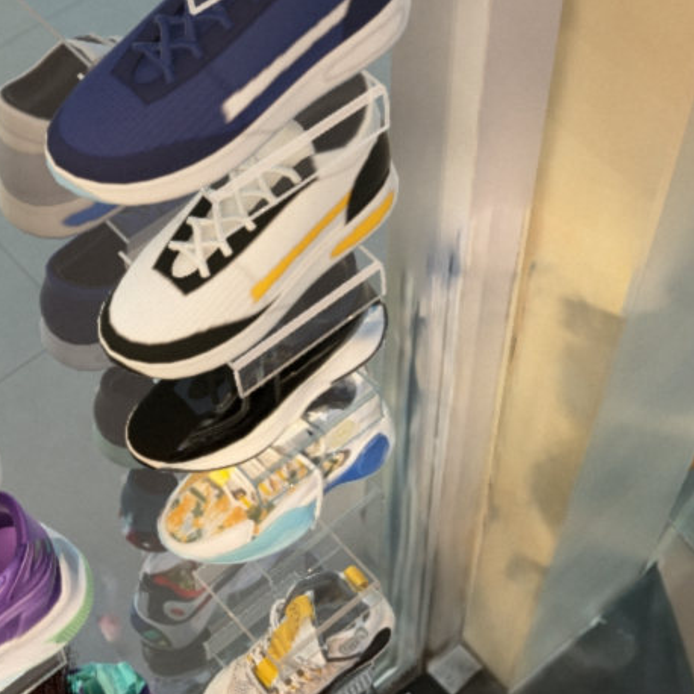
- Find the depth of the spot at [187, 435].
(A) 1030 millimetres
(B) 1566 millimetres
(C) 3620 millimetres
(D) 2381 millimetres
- (A)
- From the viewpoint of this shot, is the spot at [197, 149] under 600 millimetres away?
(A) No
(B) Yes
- (A)
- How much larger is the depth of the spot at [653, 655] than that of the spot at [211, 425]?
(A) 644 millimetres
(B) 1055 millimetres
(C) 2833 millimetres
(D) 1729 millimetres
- (B)
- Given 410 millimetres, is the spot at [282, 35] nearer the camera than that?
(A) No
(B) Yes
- (A)
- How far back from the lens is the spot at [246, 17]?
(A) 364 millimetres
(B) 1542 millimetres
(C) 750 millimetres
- (C)
